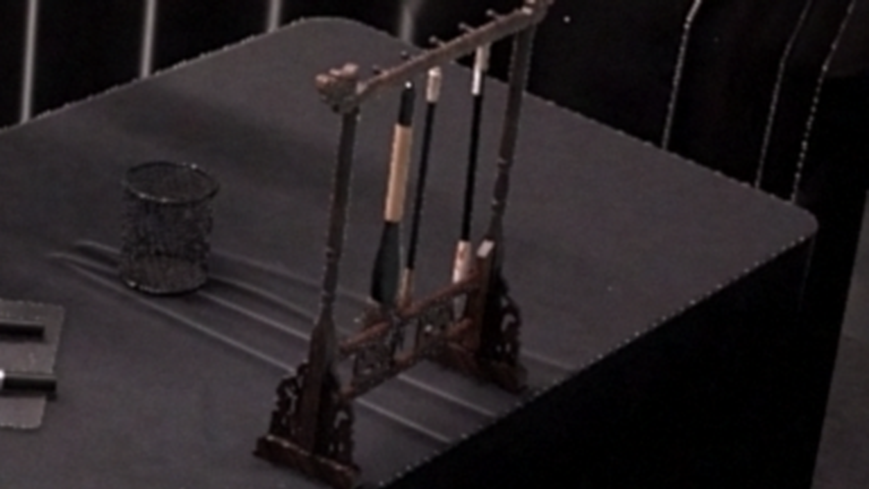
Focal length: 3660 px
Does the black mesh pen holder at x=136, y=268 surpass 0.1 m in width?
No
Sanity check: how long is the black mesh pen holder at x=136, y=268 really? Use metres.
0.13 m
